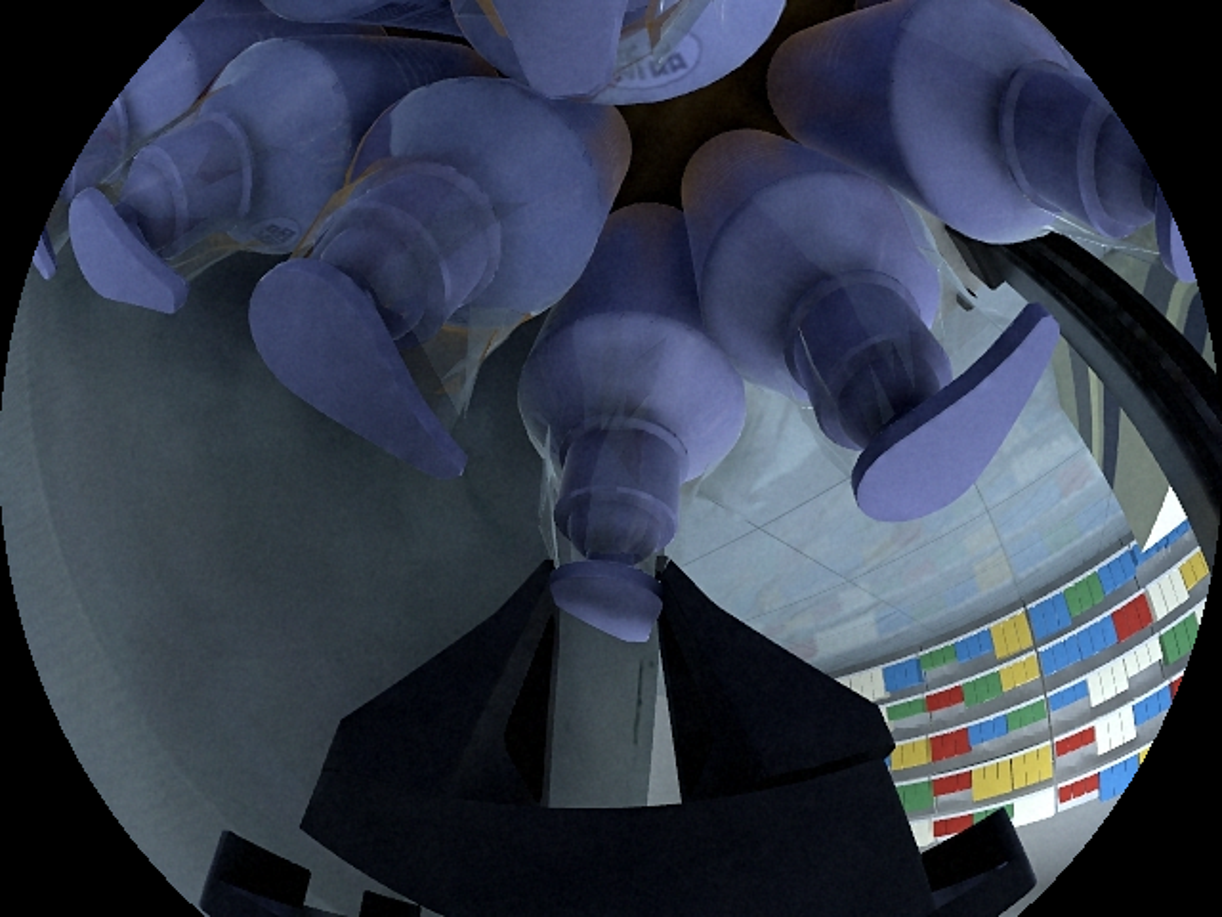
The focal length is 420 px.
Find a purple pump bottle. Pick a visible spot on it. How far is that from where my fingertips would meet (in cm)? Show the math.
Where the fingertips would meet: at (606, 574), depth: about 11.5 cm
Purple pump bottle: at (608, 476), depth: about 10.3 cm
Forward = object depth - fingertip depth = 10.3 - 11.5 = -1.2 cm
Right of the fingertips: about 0.1 cm
Down from the fingertips: about -2.8 cm
Total distance = sqrt(forward^2 + right^2 + down^2) = sqrt((-1.2)^2 + 0.1^2 + (-2.8)^2) = 3.0 cm
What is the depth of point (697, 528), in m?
1.597
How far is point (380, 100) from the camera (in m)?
0.085
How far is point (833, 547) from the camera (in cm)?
163.1
